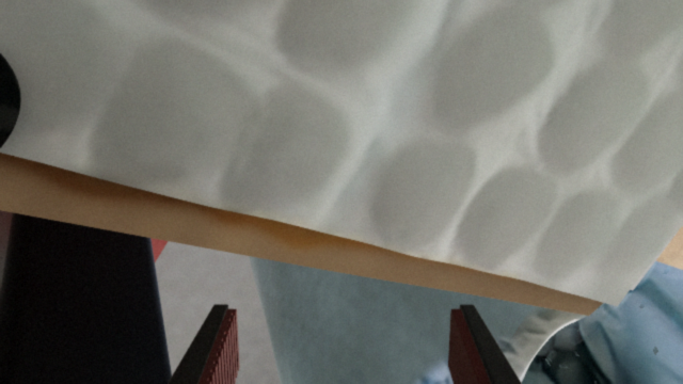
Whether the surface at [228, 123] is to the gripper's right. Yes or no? No.
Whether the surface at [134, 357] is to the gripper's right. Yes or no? No.
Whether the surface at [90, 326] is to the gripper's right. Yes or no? No.
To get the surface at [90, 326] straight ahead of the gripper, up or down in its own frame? Shift down.
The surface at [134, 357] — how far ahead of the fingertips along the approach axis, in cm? About 31.6 cm, forward only.
